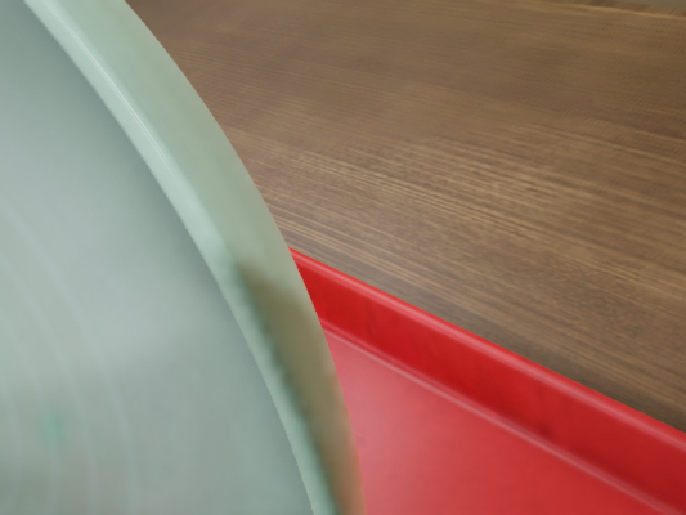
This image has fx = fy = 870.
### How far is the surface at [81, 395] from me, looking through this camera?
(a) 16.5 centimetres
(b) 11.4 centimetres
(b)

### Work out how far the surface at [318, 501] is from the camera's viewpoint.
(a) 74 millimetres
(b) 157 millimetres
(a)

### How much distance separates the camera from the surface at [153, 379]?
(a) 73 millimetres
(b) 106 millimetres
(b)

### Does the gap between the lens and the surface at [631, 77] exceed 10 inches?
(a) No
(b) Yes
(b)

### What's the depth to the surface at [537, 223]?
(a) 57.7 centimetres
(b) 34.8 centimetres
(b)

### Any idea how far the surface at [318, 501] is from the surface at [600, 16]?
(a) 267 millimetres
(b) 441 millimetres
(b)

